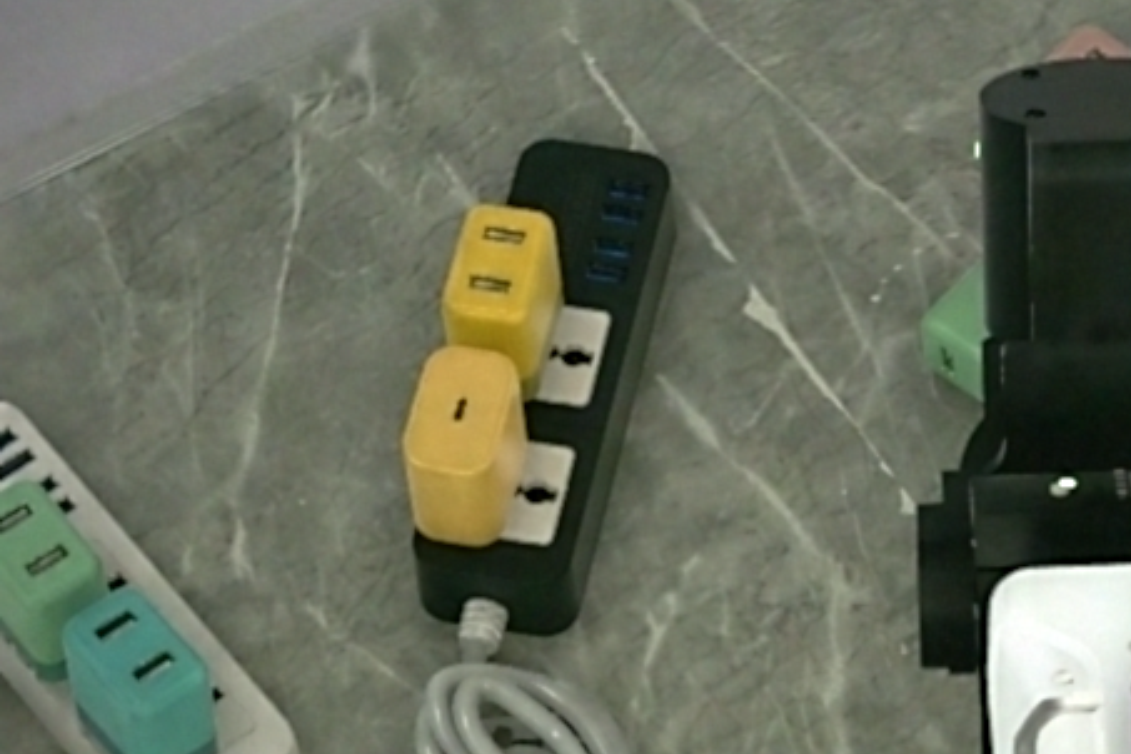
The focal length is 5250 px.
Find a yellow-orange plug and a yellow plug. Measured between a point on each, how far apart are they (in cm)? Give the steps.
Yellow-orange plug: at (453, 500), depth ≈ 153.3 cm
Yellow plug: at (500, 260), depth ≈ 155.5 cm
Gap in the image plane ≈ 7.1 cm
Depth gap = 155.5 - 153.3 = 2.2 cm
Total distance = sqrt(gap in the image plane^2 + depth gap^2) = sqrt(7.1^2 + 2.2^2) = 7.4 cm
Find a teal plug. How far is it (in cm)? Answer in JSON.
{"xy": [146, 720], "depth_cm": 147.4}
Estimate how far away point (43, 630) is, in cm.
150.2
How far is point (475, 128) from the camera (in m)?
1.675
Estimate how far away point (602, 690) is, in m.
1.564
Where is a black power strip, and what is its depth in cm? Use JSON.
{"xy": [508, 582], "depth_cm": 155.0}
